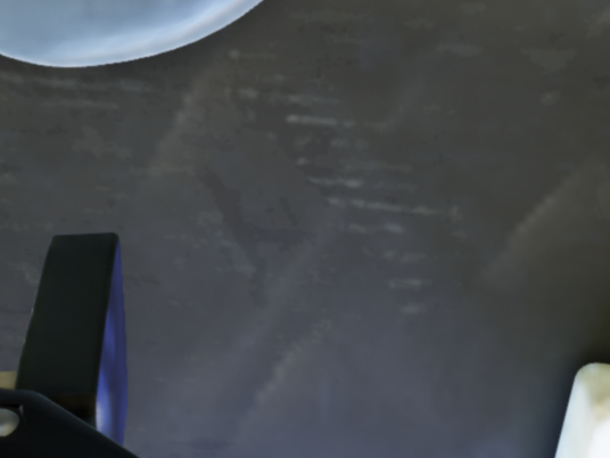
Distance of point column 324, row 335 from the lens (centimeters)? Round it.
approximately 27 centimeters
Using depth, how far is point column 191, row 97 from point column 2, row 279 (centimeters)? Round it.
approximately 5 centimeters
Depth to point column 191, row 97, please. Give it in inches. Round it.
approximately 10 inches
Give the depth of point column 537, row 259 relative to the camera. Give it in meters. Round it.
approximately 0.26 meters
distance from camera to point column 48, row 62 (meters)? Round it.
approximately 0.21 meters
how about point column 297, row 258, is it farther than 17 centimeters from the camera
yep
